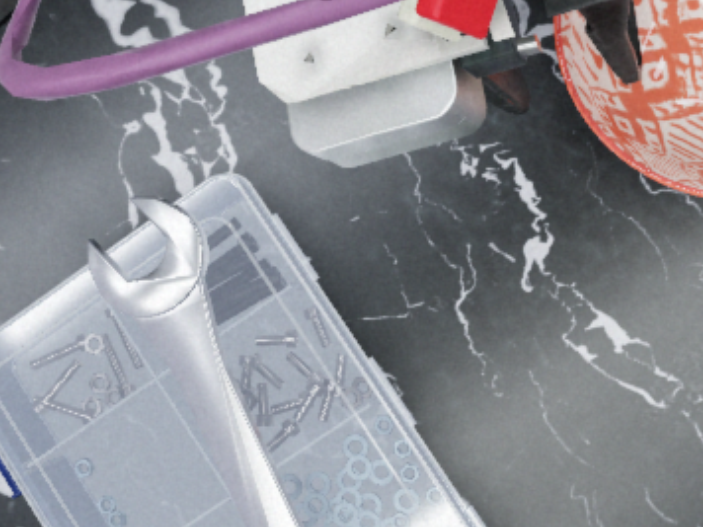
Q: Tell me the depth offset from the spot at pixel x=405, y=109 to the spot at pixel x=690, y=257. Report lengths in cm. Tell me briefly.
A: Close to 21.0 cm.
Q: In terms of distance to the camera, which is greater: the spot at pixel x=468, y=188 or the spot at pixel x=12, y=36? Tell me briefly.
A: Probably the spot at pixel x=468, y=188.
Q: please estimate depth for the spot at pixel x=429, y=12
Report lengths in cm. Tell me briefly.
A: Maybe 29.1 cm.
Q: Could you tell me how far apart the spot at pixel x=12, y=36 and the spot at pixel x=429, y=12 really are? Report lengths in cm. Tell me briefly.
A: About 9.3 cm.
